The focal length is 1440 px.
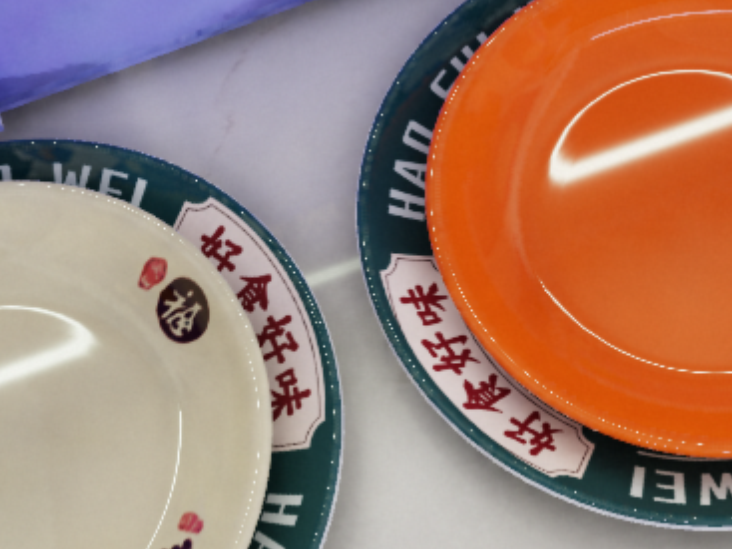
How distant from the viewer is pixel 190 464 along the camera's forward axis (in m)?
0.374

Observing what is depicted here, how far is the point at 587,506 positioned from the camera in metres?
0.352

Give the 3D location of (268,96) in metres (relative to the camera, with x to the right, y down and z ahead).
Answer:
(-0.030, -0.054, 0.437)

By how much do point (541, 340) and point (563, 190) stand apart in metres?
0.048

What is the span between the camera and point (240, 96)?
0.438m

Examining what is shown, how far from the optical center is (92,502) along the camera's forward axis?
0.374 meters

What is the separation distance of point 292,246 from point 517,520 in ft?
0.334

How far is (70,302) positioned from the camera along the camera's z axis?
0.399m

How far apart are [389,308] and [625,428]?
0.231 feet

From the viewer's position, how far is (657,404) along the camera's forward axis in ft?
1.192

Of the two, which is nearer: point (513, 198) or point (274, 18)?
point (513, 198)

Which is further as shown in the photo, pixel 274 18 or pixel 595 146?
pixel 274 18

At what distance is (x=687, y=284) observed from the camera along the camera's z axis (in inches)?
15.02

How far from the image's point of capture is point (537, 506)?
1.228 feet

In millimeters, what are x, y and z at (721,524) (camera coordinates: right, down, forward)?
(85, 60, 345)

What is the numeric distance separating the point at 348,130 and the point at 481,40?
48 mm

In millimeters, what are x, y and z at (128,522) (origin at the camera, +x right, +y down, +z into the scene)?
(-59, 61, 371)

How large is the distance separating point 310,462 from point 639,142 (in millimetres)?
128

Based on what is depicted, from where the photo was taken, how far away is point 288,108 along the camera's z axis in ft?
1.426
